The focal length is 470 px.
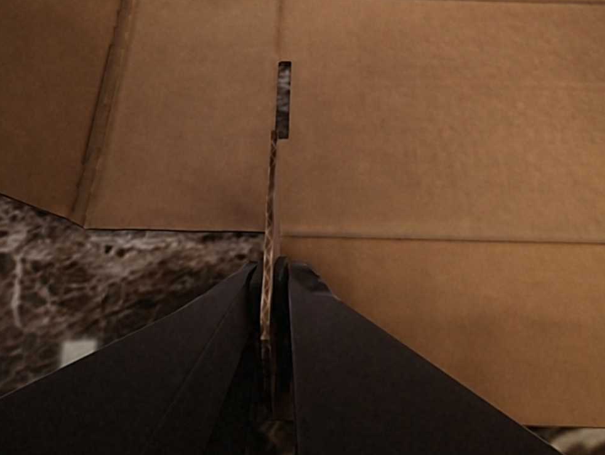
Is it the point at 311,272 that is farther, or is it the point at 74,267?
the point at 74,267

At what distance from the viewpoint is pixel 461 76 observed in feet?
0.491

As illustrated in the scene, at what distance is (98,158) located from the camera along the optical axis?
0.137m

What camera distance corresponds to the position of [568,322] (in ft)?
0.372

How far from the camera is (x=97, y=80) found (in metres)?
0.143

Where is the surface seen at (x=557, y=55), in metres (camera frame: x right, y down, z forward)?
(0.084, -0.057, 0.154)

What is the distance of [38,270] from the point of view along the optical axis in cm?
12.5

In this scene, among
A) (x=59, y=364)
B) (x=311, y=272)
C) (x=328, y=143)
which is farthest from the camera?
(x=328, y=143)

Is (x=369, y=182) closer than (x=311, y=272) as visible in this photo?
No

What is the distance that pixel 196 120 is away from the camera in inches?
5.58

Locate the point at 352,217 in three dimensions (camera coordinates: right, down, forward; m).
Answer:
(0.014, -0.003, 0.130)

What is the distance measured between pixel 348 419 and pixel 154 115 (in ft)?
0.419

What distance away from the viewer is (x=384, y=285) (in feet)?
0.390

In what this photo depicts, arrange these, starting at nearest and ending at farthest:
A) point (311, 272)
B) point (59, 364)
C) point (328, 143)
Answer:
point (311, 272), point (59, 364), point (328, 143)

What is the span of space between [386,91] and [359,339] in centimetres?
11.2

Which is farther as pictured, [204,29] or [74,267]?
[204,29]

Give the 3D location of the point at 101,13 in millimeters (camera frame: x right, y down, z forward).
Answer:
(-65, -69, 149)

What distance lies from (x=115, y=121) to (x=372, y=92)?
79 millimetres

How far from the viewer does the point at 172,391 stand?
1.59 inches

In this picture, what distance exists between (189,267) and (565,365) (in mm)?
95

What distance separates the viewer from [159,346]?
5.0cm

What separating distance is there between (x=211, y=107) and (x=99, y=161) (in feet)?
0.120
